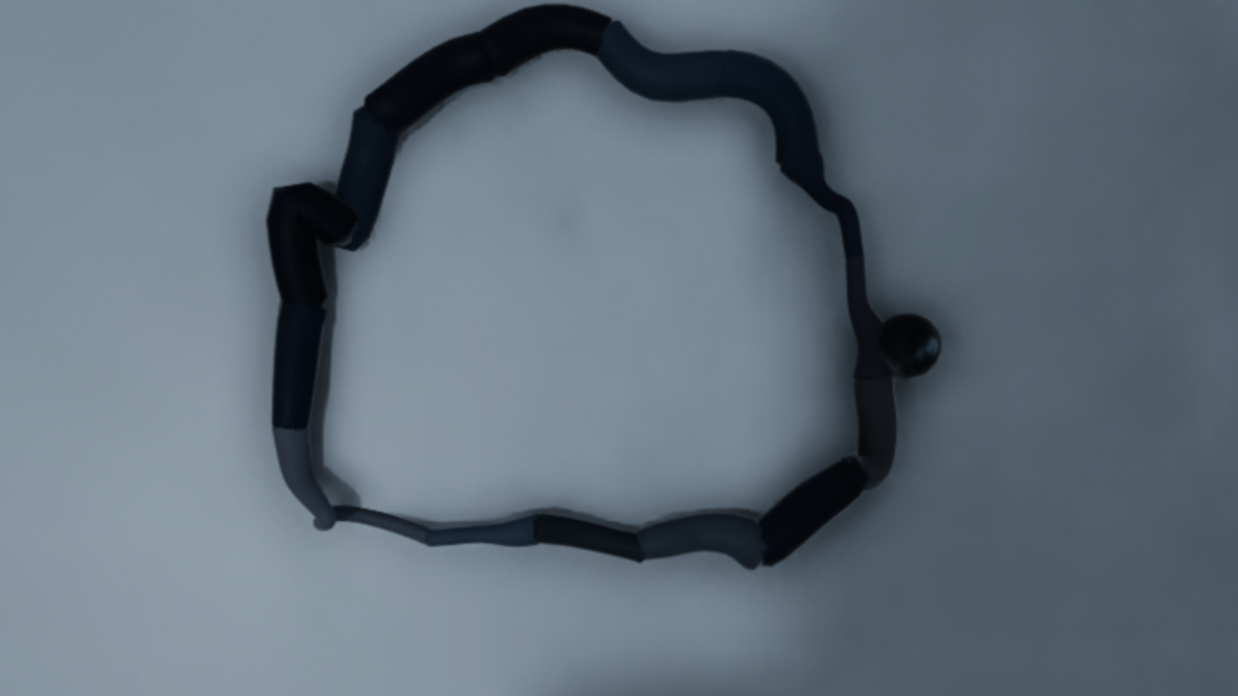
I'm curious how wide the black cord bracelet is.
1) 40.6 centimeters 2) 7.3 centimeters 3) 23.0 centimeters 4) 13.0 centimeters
2
